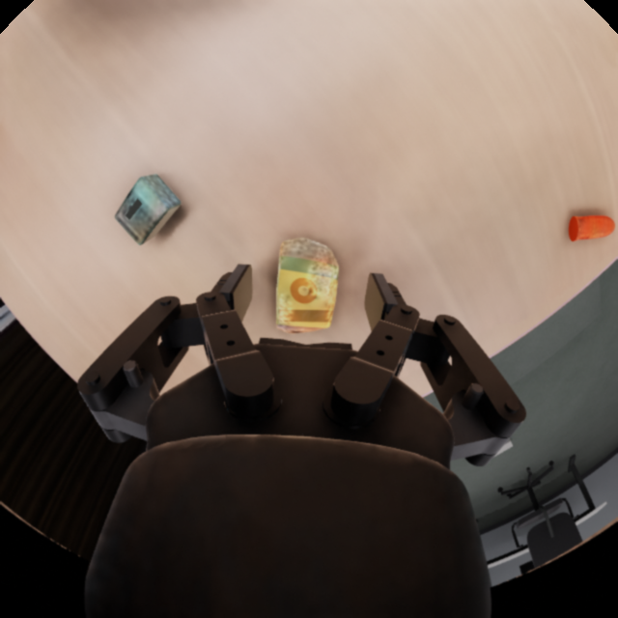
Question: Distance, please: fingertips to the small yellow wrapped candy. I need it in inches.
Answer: 0.4

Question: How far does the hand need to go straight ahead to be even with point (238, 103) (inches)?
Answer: 0.8

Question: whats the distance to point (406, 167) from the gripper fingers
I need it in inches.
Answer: 3.4

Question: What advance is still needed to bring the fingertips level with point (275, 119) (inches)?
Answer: 0.8

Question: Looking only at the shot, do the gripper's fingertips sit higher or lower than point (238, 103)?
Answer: lower

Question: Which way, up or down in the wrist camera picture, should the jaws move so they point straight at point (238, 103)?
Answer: up

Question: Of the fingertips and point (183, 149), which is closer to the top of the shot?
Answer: point (183, 149)

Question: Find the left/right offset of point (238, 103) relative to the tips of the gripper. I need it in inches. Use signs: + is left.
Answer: +1.5

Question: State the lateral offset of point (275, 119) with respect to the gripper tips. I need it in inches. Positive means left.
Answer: +0.7

